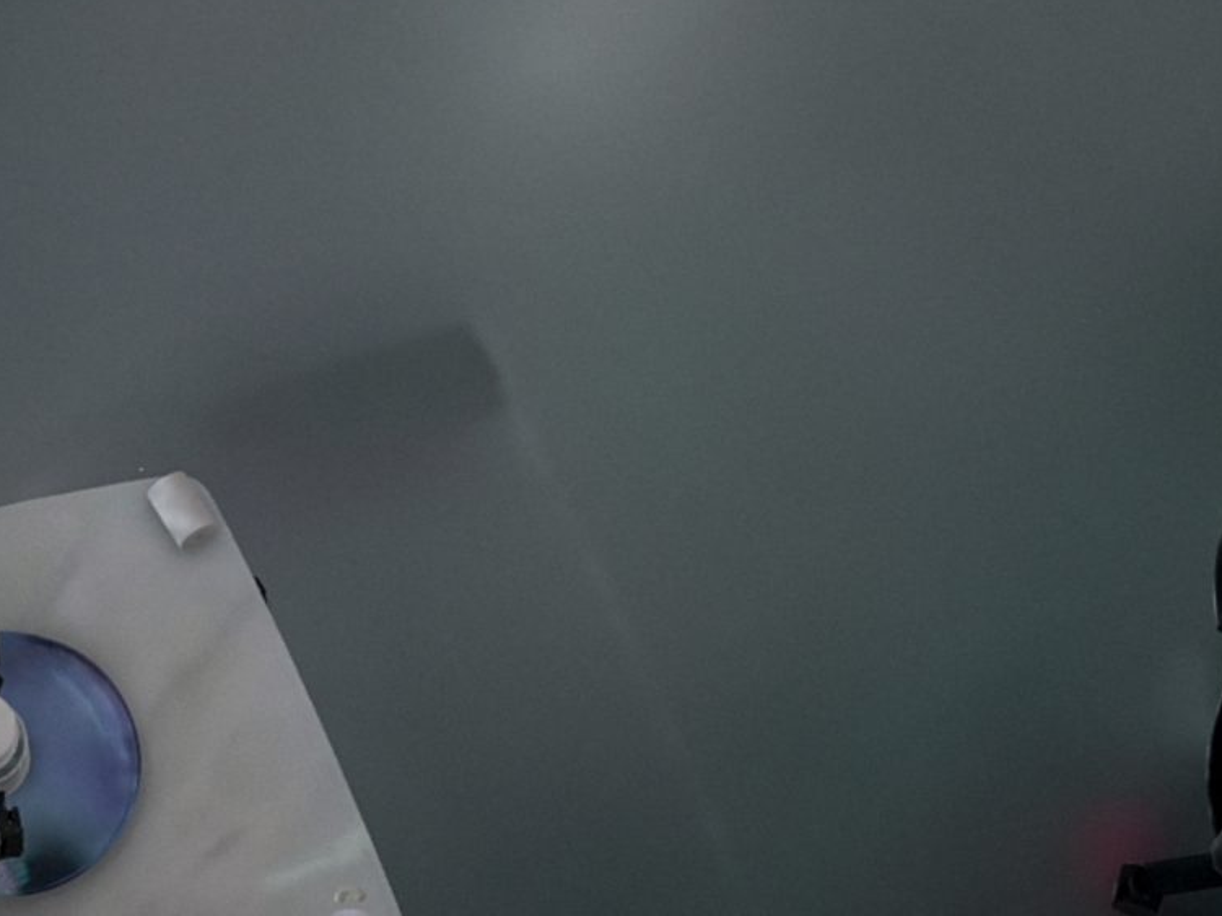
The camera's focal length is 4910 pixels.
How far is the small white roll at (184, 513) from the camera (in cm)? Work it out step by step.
True size ≈ 7.0 cm
Endpoints: (162, 478), (201, 541)
Size in pixels = sqrt((201 - 162)^2 + (541 - 478)^2) = 74 px
Depth = focal length * true size / size in pixels = 4910 * 7.0 / 74 = 464.5 cm
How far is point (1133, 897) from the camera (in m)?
5.205
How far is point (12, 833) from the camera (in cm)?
436.4
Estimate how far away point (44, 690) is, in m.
4.509
